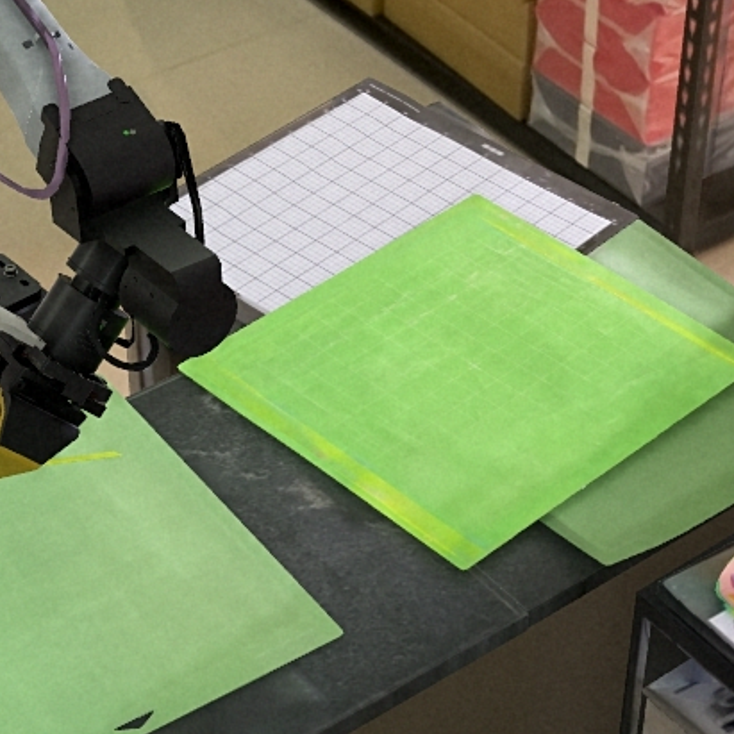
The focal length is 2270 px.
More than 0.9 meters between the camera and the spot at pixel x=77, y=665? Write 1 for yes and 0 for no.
1
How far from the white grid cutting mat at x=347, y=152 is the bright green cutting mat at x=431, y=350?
Roughly 0.30 meters
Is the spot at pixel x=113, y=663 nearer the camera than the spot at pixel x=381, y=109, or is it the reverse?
The spot at pixel x=113, y=663
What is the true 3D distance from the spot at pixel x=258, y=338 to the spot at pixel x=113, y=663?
Roughly 0.38 meters
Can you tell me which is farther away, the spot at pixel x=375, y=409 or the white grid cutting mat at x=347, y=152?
The white grid cutting mat at x=347, y=152
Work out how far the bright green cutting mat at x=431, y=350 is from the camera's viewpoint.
Roughly 1.91 meters
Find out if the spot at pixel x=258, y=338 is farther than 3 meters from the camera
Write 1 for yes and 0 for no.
0
